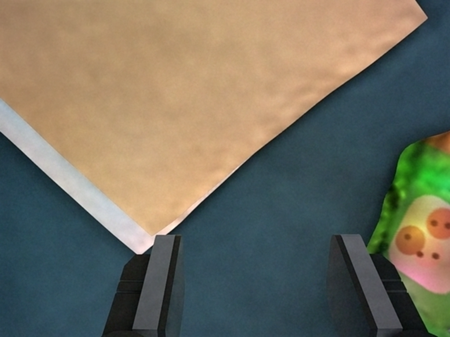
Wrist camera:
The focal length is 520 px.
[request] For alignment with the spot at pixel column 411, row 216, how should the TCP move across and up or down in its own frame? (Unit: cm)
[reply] Go 6.6 cm to the right and 2.2 cm down.
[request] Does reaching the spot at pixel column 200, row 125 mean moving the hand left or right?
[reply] Left, that's it.
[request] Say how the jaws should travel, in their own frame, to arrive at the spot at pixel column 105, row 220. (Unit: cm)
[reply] Measured from the fingertips in gripper coordinates, the spot at pixel column 105, row 220 lies 6.1 cm to the left, 3.4 cm down and 8.2 cm forward.
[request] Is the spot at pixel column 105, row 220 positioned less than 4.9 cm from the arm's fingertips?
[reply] no
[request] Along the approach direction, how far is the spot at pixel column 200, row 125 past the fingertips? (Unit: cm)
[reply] Estimated 8.1 cm.
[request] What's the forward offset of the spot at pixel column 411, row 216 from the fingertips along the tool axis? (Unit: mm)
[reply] The spot at pixel column 411, row 216: 66 mm.
